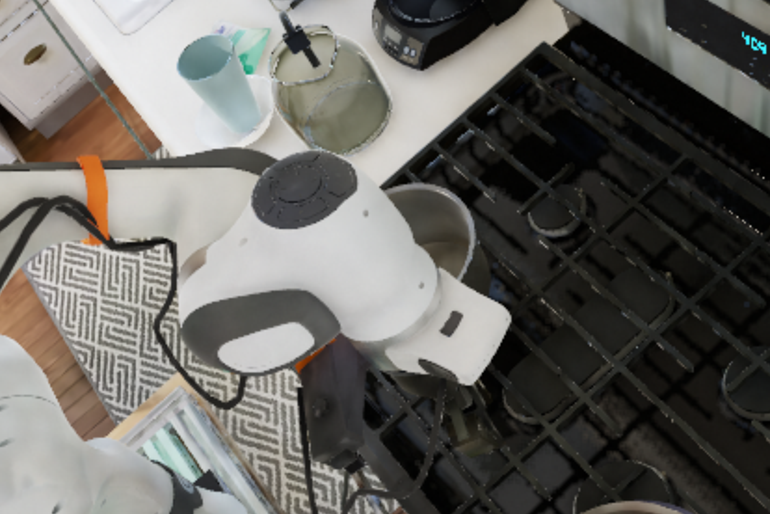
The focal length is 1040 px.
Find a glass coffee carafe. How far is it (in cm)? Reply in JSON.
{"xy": [315, 73], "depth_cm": 150.3}
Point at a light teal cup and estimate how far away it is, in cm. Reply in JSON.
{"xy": [199, 62], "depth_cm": 151.2}
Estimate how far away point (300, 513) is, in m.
2.336
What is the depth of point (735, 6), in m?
0.996
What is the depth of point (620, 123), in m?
1.337
